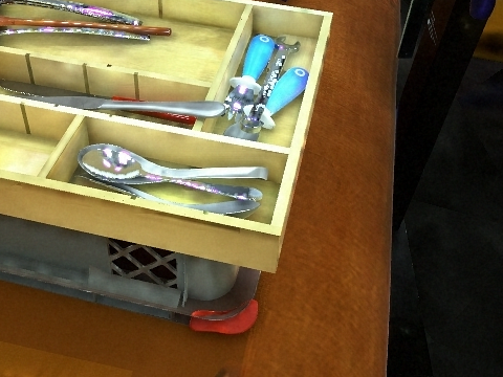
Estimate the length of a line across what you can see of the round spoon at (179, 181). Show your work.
Actual size ≈ 13.7 cm
Opposite edges: (82, 156), (244, 199)
Apparent size = √((244 - 82)² + (199 - 156)²) = 168 px
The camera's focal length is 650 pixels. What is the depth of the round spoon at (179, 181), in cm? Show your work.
Depth = focal length × actual size / apparent size = 650 × 13.7 / 168 = 53.0 cm
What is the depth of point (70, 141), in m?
0.516
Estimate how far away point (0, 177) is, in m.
0.481
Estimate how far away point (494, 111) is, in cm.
151.9
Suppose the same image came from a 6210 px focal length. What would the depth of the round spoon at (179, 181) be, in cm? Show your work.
Depth = focal length × actual size / apparent size = 6210 × 13.7 / 168 = 506.4 cm
